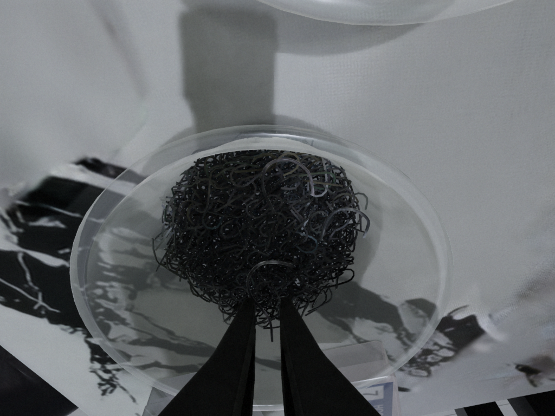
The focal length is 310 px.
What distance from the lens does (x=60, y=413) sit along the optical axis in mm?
915

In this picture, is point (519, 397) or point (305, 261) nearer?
point (305, 261)

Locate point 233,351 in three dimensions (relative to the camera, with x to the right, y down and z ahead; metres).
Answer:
(-0.010, 0.033, 0.071)

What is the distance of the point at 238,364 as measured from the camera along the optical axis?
67mm

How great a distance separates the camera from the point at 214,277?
115mm

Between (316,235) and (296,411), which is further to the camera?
(316,235)

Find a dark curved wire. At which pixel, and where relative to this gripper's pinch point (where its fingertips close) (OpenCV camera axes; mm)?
(250, 274), offset (-5, -15, -11)

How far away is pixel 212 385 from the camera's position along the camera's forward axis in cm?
6.0

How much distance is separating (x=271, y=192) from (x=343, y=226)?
0.03 metres

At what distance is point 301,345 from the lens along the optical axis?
0.07 meters

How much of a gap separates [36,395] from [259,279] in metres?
1.11

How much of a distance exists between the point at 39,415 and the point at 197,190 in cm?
118.6

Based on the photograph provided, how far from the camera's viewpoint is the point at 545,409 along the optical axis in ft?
1.55

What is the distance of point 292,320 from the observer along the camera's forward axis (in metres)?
0.09

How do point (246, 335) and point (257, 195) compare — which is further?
point (257, 195)

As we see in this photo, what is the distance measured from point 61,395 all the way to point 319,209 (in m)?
1.13

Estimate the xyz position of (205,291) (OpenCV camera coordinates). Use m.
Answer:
(-0.027, 0.031, 0.115)

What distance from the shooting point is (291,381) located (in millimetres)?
69
